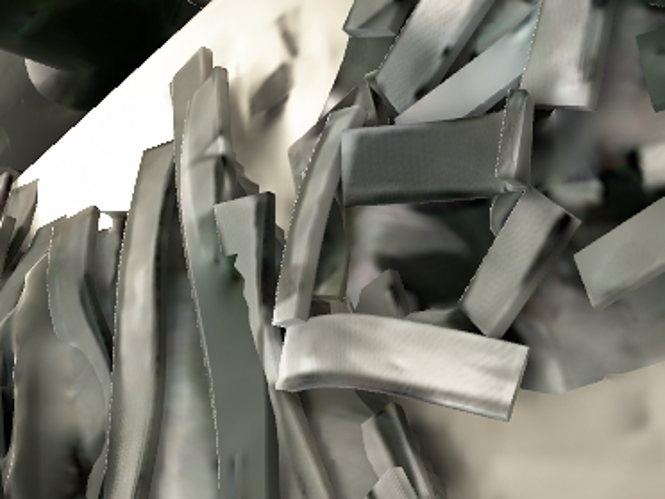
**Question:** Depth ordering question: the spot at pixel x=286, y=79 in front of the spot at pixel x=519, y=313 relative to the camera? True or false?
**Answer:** False

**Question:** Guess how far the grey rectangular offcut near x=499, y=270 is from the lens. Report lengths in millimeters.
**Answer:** 518 mm

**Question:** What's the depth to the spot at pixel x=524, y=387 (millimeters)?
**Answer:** 526 mm

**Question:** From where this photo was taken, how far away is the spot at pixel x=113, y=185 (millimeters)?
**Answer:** 772 mm

